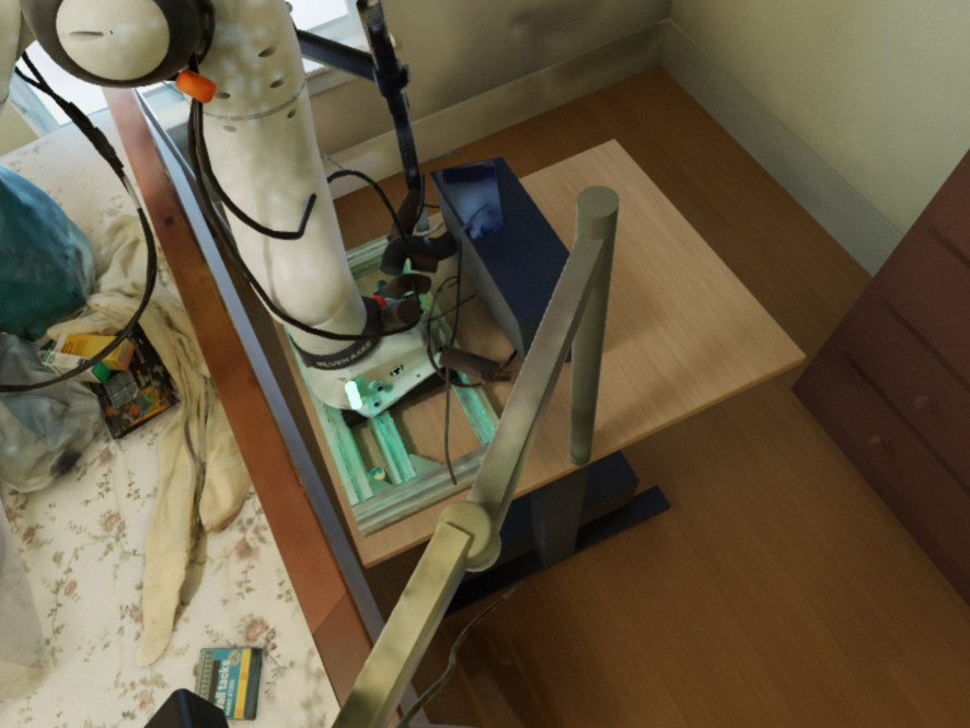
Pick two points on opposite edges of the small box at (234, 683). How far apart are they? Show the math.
True span ≈ 8.7 cm
Edge pixels: (196, 679), (259, 686)
Span in the image = √((259 − 196)² + (686 − 679)²) = 63 px
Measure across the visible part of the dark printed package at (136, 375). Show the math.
True span ≈ 12.1 cm
Edge pixels: (97, 396), (160, 364)
Span in the image = √((160 − 97)² + (396 − 364)²) = 71 px
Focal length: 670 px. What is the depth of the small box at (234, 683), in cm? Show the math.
Distance from the camera = focal length × true span ÷ span in the image = 670 × 8.7 ÷ 63 = 92.5 cm
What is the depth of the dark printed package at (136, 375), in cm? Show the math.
Distance from the camera = focal length × true span ÷ span in the image = 670 × 12.1 ÷ 71 = 114.2 cm
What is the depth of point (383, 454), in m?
0.99
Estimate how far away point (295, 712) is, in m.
0.91
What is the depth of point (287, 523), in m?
0.92
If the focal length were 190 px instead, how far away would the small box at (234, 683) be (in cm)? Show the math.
Distance from the camera = focal length × true span ÷ span in the image = 190 × 8.7 ÷ 63 = 26.2 cm
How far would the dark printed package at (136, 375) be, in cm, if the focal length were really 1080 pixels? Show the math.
Distance from the camera = focal length × true span ÷ span in the image = 1080 × 12.1 ÷ 71 = 184.1 cm
